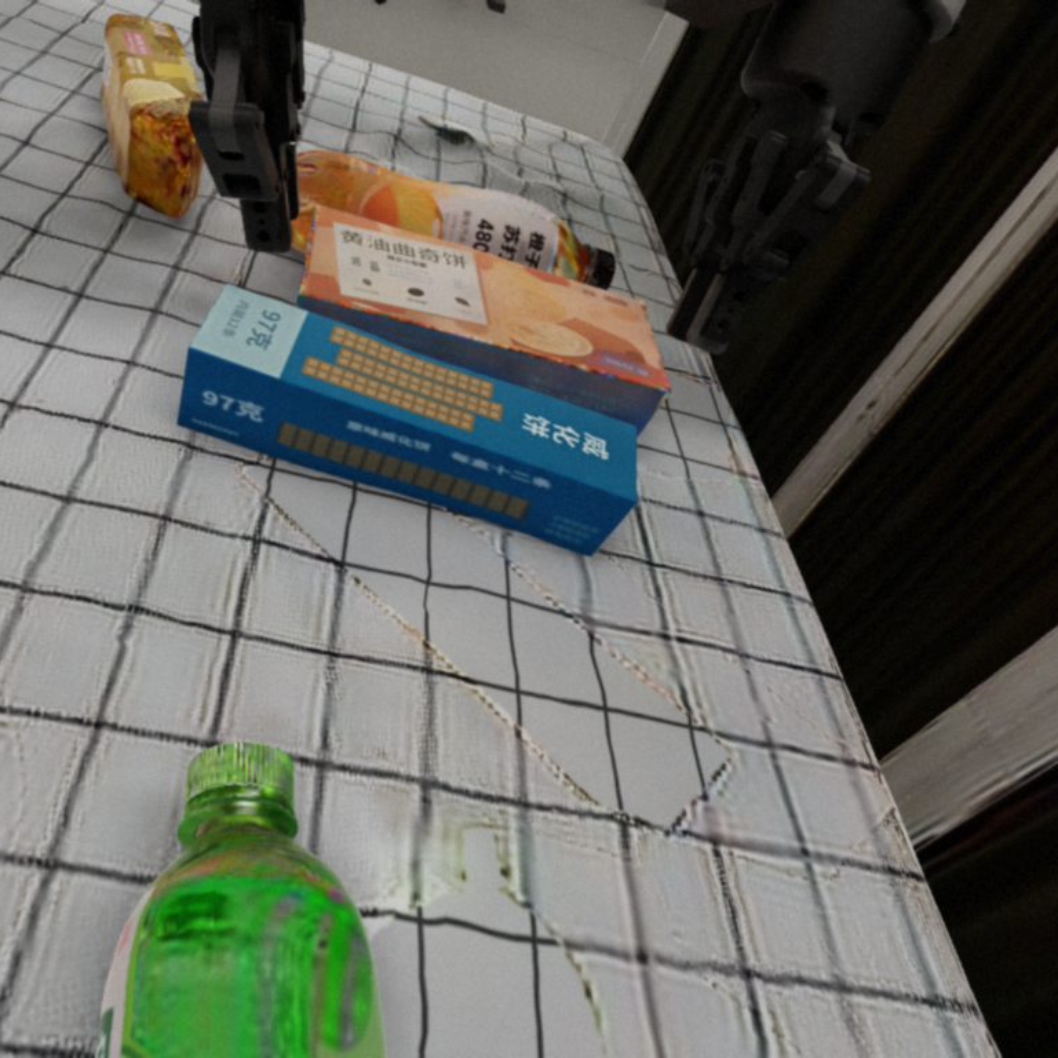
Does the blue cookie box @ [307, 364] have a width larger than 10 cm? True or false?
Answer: false
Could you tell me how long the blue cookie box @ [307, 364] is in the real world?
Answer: Around 20.3 cm, longest side.
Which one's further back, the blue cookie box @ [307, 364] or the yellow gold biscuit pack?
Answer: I think the yellow gold biscuit pack.
